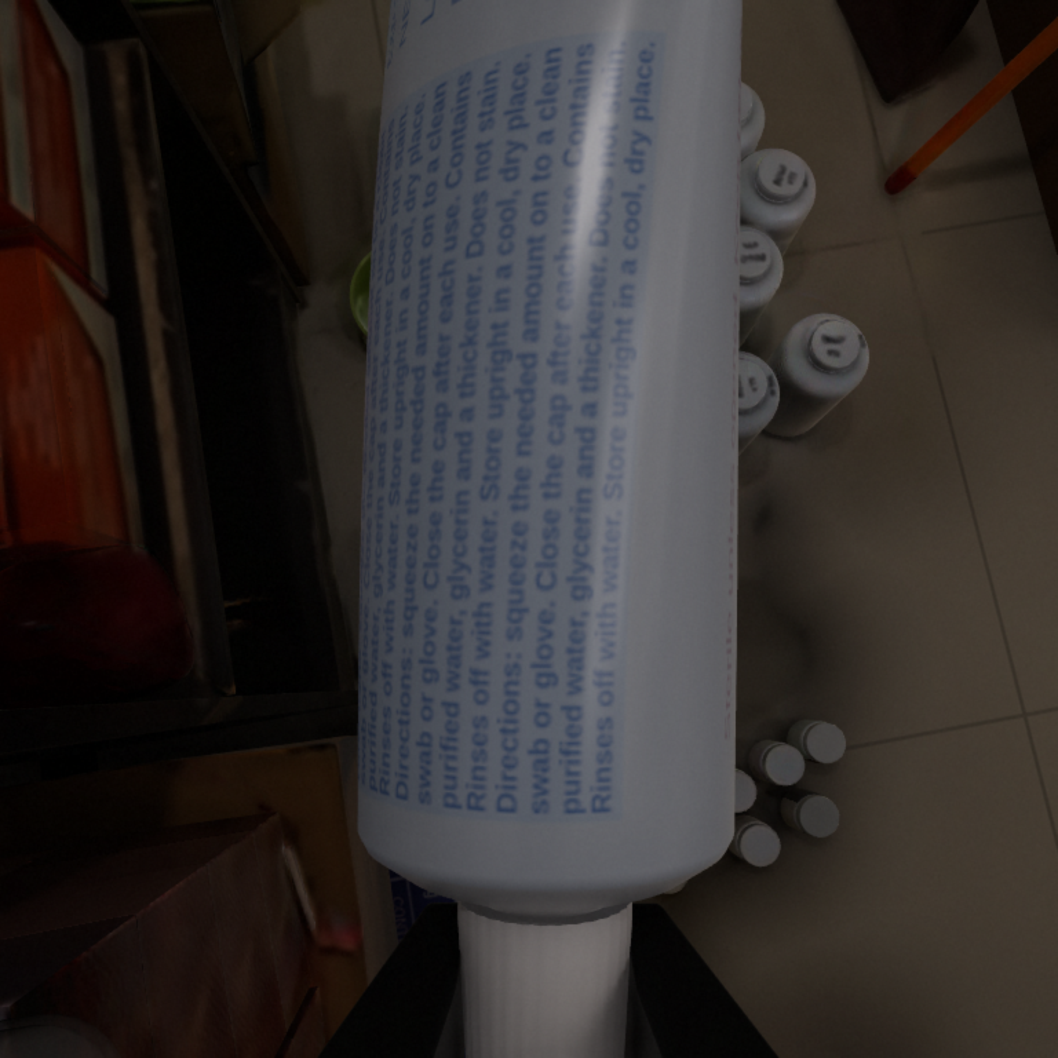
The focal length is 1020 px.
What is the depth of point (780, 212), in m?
1.081
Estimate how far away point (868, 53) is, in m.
1.293
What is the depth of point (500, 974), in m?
0.093
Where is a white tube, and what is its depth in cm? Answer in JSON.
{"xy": [601, 310], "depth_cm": 8.4}
